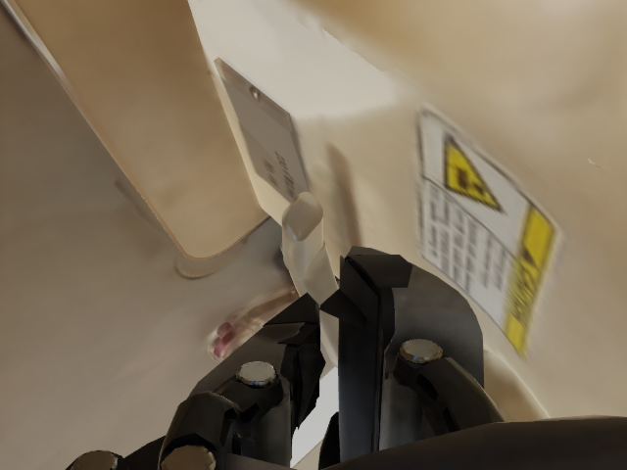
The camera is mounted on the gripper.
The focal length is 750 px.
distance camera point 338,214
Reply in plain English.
225 mm from the camera.
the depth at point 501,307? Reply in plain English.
It's about 177 mm away.
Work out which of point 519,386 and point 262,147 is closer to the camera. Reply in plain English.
Point 519,386, I think.
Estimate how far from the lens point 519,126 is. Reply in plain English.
Close to 133 mm.
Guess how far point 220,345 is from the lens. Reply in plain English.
About 322 mm from the camera.
